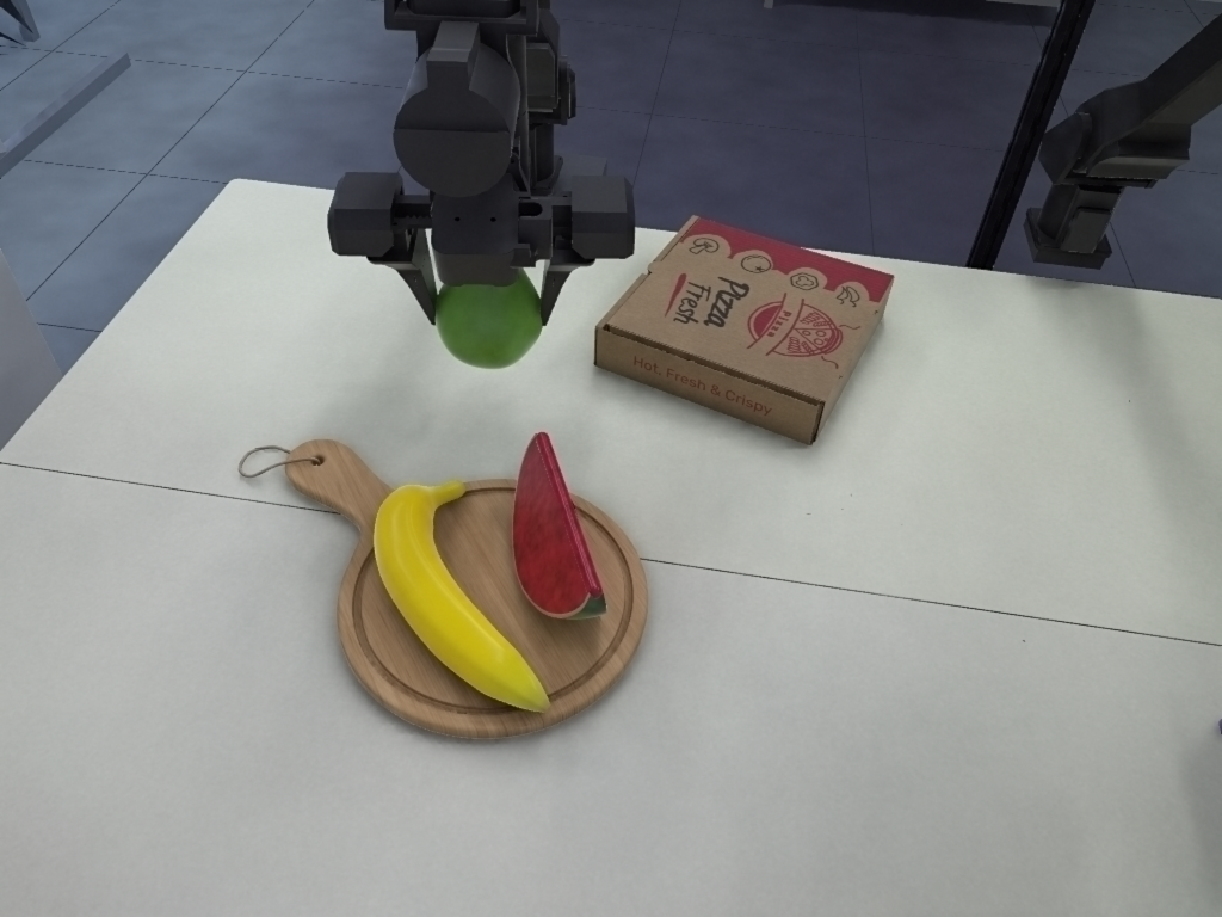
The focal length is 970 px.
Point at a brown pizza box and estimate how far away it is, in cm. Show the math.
Pixel: (791, 307)
Edges: (636, 280), (857, 362)
Apparent size = sqrt((857 - 636)^2 + (362 - 280)^2) = 236 px
Actual size ≈ 18.5 cm
Distance = focal length * actual size / apparent size = 970 * 18.5 / 236 = 76.0 cm
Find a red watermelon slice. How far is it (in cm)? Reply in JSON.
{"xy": [559, 586], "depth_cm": 54.6}
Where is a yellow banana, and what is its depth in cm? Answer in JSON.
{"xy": [458, 648], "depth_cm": 52.9}
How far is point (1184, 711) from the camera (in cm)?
56.6
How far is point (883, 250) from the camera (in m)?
2.301
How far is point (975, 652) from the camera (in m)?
0.589
